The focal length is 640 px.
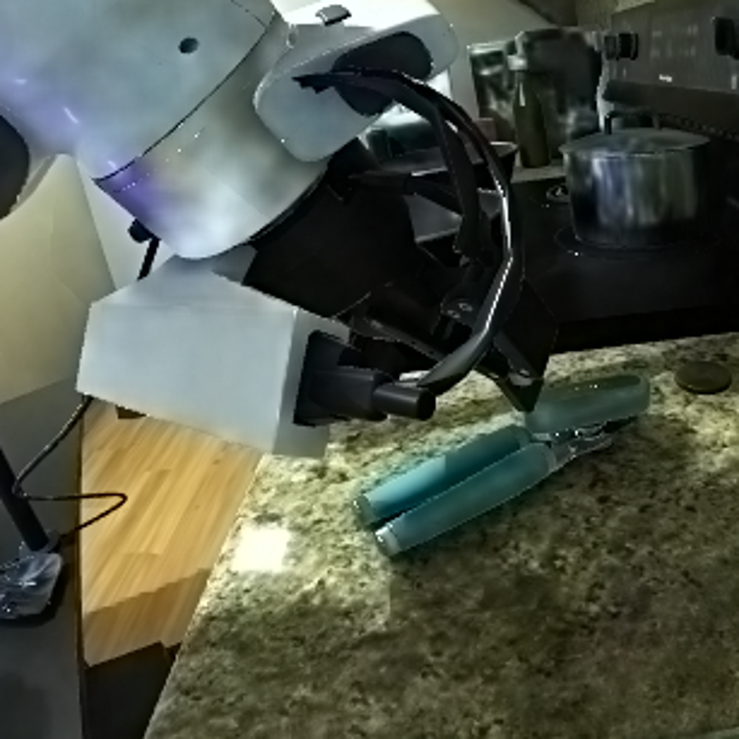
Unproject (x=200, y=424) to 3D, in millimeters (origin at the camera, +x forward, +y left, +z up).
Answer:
(179, 49, -16)

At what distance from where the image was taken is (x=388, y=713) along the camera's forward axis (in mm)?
269

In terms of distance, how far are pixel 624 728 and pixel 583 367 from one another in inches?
13.60

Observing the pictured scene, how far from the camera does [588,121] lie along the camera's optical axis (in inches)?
57.24

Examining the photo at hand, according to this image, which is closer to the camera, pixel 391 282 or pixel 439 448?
pixel 391 282

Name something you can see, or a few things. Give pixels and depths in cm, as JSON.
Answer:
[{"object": "steel pot", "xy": [624, 205], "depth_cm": 70.4}, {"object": "teal can opener", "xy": [593, 408], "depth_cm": 39.6}]

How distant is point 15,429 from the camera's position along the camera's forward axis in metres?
0.963

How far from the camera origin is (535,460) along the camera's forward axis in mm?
388

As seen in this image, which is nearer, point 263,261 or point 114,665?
point 263,261

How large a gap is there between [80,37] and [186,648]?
0.310 metres

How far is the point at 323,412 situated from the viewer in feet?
0.516

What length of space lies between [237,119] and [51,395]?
104.5cm

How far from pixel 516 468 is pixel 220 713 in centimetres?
22.4

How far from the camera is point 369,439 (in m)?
0.497

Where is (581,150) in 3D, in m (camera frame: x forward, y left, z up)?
(0.718, -0.256, 0.268)

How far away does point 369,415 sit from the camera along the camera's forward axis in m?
0.147

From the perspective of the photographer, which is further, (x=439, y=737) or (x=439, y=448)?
(x=439, y=448)

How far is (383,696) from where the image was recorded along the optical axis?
27.8cm
